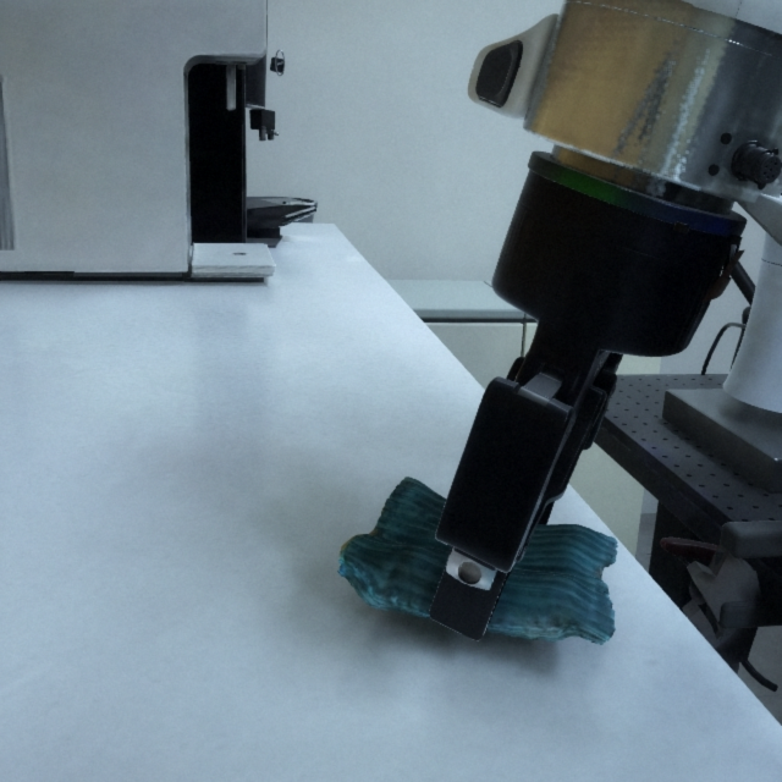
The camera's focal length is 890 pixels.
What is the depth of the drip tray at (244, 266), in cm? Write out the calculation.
True size ≈ 9.8 cm
Edges: (190, 260), (272, 260)
Apparent size = 272 − 190 = 82 px
Depth = focal length × true size / apparent size = 890 × 9.8 / 82 = 106.4 cm
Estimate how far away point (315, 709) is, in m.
0.303
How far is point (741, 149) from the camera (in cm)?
25.9
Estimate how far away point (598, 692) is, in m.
0.319
